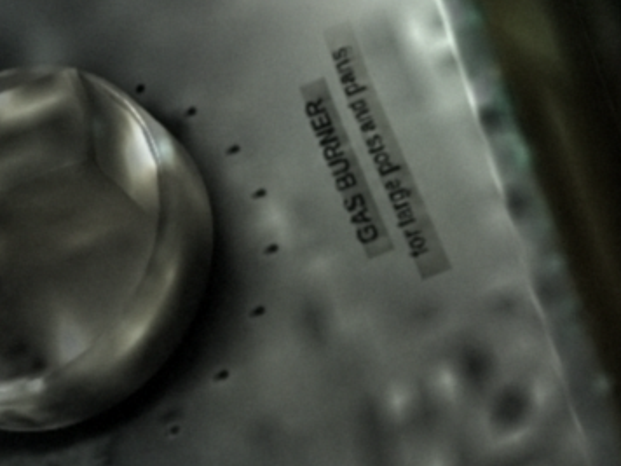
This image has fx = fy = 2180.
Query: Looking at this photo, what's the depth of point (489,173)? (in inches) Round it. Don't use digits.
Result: twelve inches
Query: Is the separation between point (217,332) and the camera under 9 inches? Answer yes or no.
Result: no
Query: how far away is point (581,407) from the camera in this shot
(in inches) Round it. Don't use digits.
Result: eleven inches
